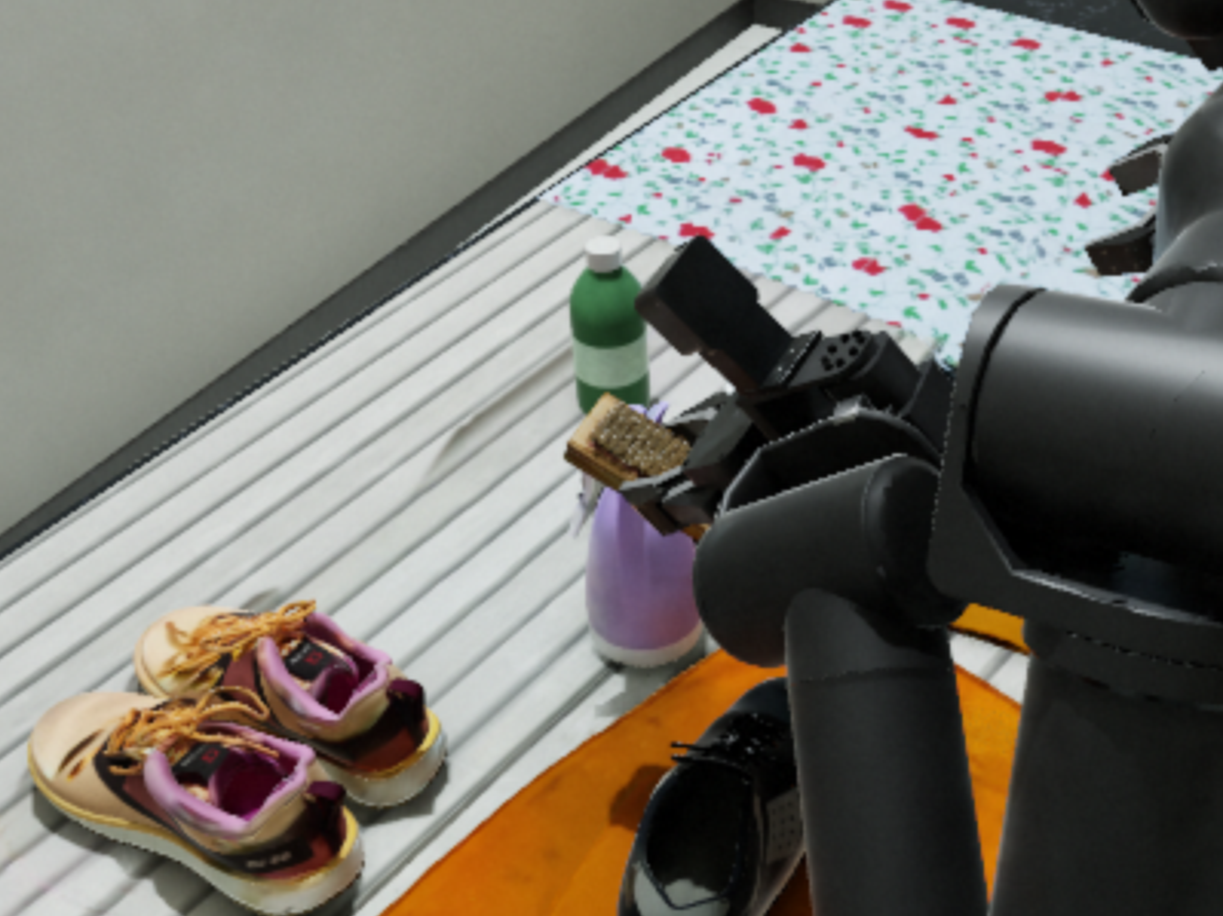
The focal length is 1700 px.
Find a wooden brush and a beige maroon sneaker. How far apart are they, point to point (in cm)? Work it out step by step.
Wooden brush: at (617, 427), depth ≈ 100.6 cm
Beige maroon sneaker: at (170, 761), depth ≈ 106.4 cm
Offset in the image plane ≈ 35.3 cm
Depth offset = 106.4 - 100.6 = 5.8 cm
Distance = √(offset in the image plane² + depth offset²) = √(35.3² + 5.8²) = 35.8 cm
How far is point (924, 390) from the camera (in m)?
0.814
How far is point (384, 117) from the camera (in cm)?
287.6
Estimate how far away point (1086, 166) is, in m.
1.754
